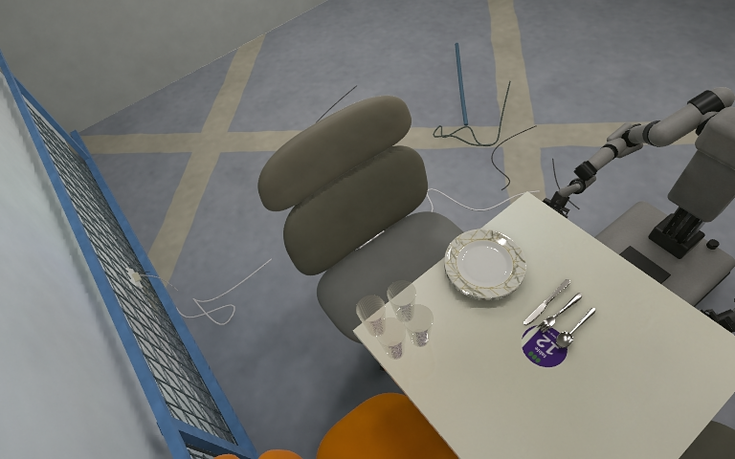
the clear drinking glass located at (423, 317) observed depth (m)	1.29
the spot at pixel (728, 410) z-depth (m)	1.76
the spot at pixel (370, 154) vs the spot at pixel (666, 304) depth delta (m)	0.36
the white marbled plate located at (471, 268) or the spot at pixel (55, 353) farther away	white marbled plate located at (471, 268)
spatial distance the spot at pixel (122, 393) to the white marbled plate located at (471, 268) (m)	1.16
spatial distance the clear drinking glass located at (423, 317) to the spot at pixel (359, 173) (m)	0.64
depth at the spot at pixel (359, 173) (m)	1.68
